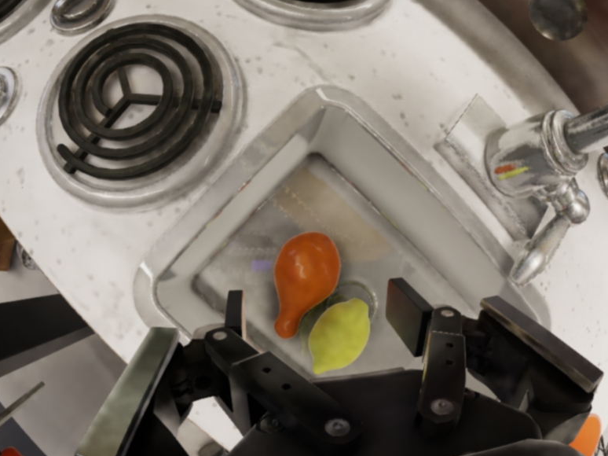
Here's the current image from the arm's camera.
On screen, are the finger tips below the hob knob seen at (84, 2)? Yes.
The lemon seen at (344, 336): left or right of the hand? The answer is right.
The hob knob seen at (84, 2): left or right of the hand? The answer is left.
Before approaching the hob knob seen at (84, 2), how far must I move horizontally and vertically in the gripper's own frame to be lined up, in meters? The gripper should go 0.148 m left and 0.178 m up.
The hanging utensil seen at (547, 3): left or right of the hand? The answer is right.
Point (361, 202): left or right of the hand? The answer is right.
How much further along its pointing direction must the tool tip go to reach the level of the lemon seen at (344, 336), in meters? It's 0.039 m.
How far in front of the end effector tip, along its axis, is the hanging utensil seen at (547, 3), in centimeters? Looks like 1.0 cm.
